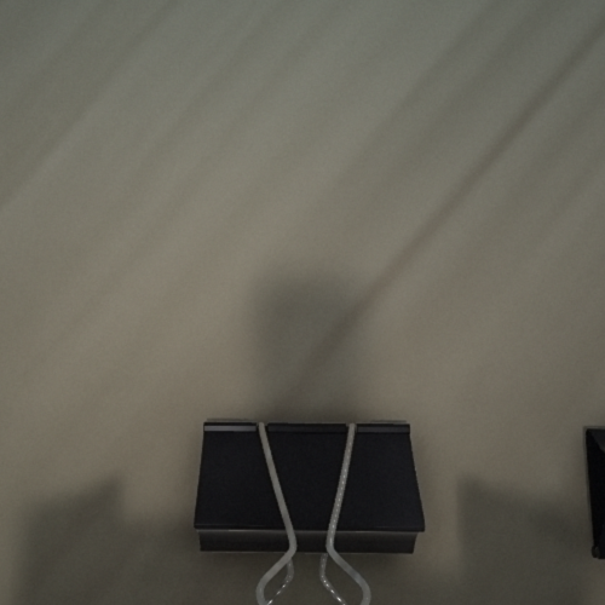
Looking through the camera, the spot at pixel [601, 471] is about 182 millimeters away.
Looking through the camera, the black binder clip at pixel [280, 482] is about 169 millimeters away.
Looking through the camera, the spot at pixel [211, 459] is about 173 millimeters away.
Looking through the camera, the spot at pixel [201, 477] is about 169 millimeters away.
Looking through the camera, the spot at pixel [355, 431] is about 180 millimeters away.
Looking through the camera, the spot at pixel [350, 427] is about 179 millimeters away.
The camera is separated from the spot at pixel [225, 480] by 168 millimeters.
